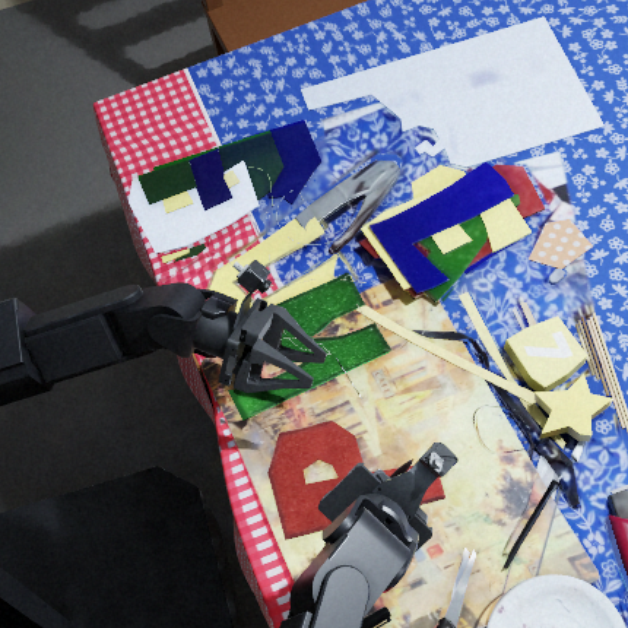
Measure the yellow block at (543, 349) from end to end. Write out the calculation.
Physical size ≈ 8.1 cm
Edges: (529, 327), (565, 381)
Apparent size = √((565 - 529)² + (381 - 327)²) = 65 px
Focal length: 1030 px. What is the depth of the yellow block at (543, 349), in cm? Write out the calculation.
Depth = focal length · physical size / apparent size = 1030 · 8.1 / 65 = 128.4 cm
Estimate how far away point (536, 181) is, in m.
1.400
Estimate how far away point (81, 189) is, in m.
2.447
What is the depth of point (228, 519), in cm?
202.9
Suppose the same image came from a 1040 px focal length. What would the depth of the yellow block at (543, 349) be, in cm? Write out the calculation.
Depth = focal length · physical size / apparent size = 1040 · 8.1 / 65 = 129.6 cm
